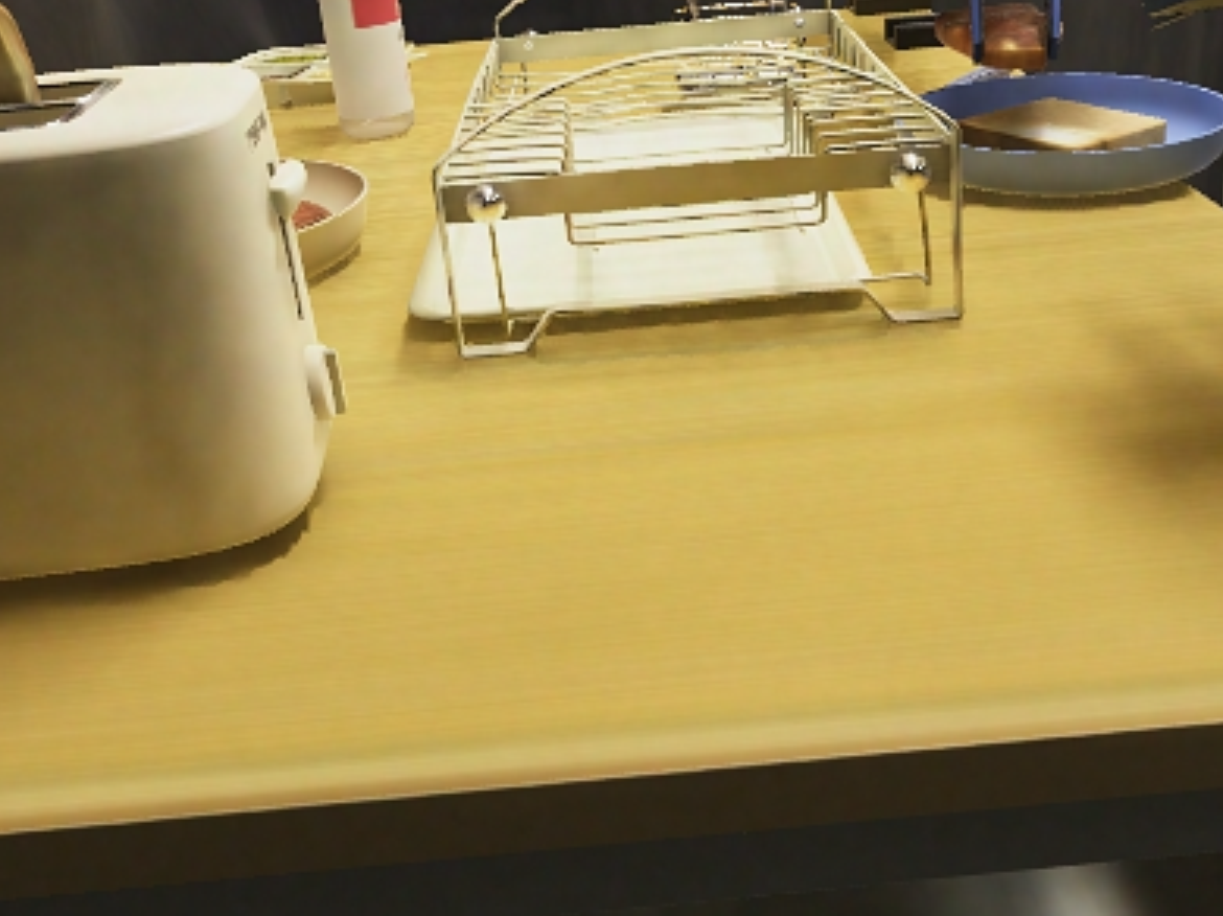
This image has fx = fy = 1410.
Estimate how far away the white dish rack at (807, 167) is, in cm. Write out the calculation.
Actual span ≈ 26.4 cm
Opposite edges: (436, 163), (952, 121)
Apparent span = √((952 - 436)² + (163 - 121)²) = 518 px
Distance from the camera = focal length × actual span / apparent span = 1410 × 26.4 / 518 = 71.9 cm
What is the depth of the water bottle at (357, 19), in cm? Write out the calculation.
Actual span ≈ 6.0 cm
Opposite edges: (323, 25), (401, 13)
Apparent span = √((401 - 323)² + (25 - 13)²) = 79 px
Distance from the camera = focal length × actual span / apparent span = 1410 × 6.0 / 79 = 107.1 cm
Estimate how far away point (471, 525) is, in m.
0.542
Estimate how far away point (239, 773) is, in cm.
41.7
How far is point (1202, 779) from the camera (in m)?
0.412
